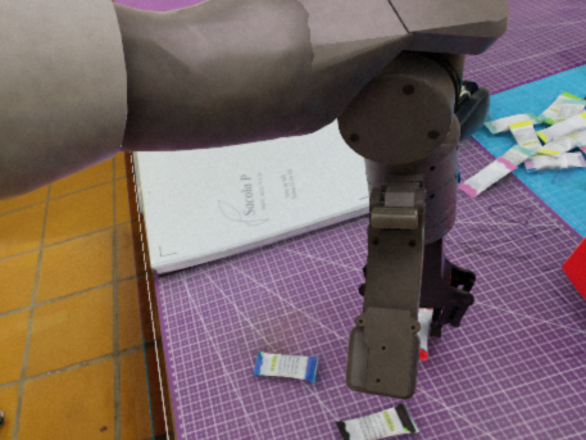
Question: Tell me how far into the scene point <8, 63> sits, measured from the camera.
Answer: ~149 millimeters

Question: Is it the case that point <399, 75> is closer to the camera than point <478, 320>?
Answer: yep

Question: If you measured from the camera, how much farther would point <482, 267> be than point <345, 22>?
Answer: ~323 millimeters

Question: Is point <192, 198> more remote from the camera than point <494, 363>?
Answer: yep

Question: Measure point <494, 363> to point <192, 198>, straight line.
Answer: ~407 millimeters

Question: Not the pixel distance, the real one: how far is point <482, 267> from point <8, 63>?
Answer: ~500 millimeters

